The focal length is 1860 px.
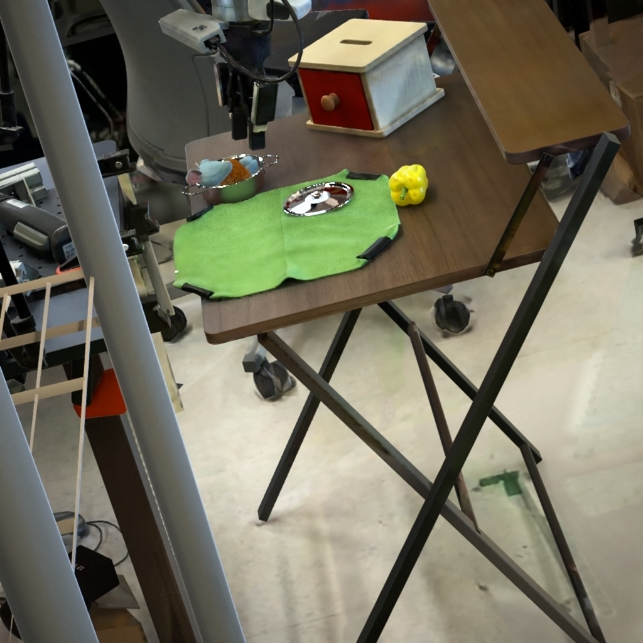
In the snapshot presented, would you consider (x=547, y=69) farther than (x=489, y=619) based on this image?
No

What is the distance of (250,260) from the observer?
2358 millimetres

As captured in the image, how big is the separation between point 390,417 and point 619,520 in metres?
0.553

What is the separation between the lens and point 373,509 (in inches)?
120.75

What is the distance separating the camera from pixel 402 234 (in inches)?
91.95

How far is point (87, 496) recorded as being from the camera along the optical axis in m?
3.304

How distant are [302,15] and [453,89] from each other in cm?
34.5

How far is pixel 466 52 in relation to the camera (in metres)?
2.472

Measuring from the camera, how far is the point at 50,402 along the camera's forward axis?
3633 millimetres

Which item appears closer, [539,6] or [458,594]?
[539,6]

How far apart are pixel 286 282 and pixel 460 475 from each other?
416mm

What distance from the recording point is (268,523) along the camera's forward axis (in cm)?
310.2

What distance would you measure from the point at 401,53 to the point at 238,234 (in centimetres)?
39.1

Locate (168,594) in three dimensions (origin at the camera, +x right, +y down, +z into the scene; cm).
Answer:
(-21.4, 38.3, 260.1)

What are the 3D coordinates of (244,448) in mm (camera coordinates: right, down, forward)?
(-138, 228, 3324)

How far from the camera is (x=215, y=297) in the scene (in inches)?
90.16

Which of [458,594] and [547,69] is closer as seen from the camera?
[547,69]
